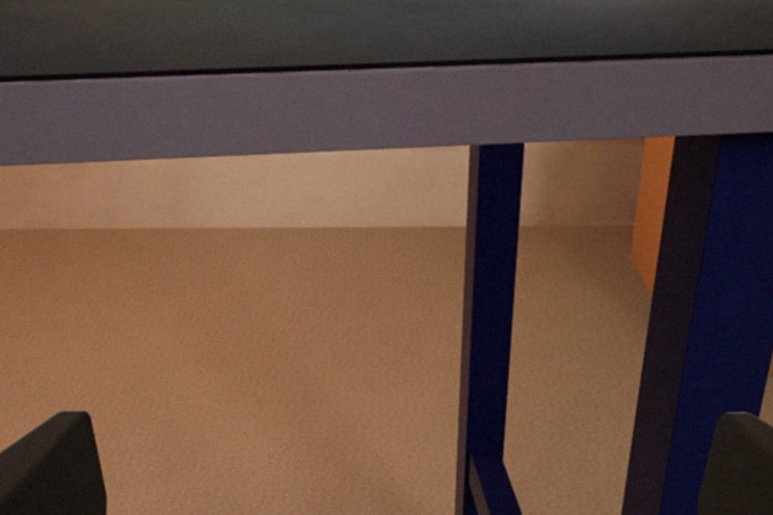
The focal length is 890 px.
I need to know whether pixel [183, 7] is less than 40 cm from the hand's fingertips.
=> Yep.
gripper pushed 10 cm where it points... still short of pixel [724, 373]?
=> Yep.
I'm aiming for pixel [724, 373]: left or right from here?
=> Right.
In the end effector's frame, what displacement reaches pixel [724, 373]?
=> Right by 15.0 cm, then down by 18.2 cm, then forward by 23.6 cm.
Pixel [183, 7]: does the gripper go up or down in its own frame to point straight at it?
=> Down.
